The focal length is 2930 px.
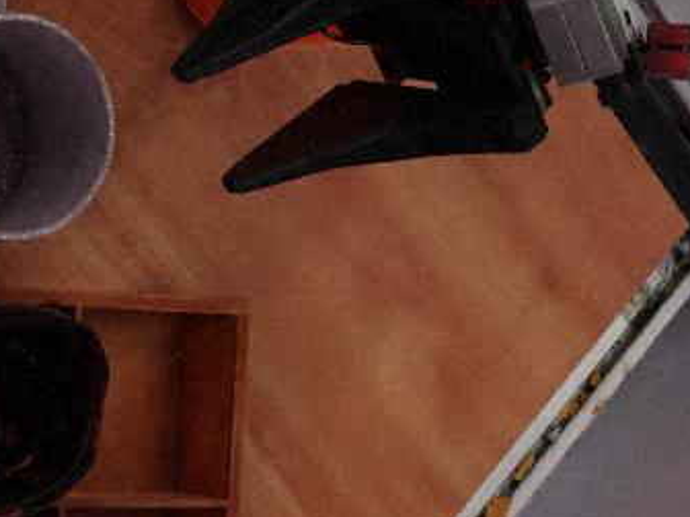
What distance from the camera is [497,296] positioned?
55.02 inches

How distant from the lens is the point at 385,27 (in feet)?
3.788

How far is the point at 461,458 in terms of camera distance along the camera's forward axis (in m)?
1.385

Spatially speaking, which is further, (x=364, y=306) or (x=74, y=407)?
(x=364, y=306)

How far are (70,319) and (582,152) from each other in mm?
353

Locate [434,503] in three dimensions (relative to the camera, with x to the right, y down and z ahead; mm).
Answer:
(42, 115, 1376)

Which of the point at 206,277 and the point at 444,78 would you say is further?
the point at 206,277

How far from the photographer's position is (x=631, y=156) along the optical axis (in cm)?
144.7

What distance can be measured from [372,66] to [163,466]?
0.704 feet

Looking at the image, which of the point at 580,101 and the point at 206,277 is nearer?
the point at 206,277

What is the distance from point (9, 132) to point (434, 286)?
0.798ft

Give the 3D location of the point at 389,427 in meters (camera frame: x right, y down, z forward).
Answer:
(0.020, 0.079, 1.360)

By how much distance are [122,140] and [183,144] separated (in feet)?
0.105

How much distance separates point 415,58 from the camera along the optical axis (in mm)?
1187

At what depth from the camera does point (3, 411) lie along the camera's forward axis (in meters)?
1.189

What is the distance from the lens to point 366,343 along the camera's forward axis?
1351mm

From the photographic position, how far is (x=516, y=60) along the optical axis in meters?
1.111
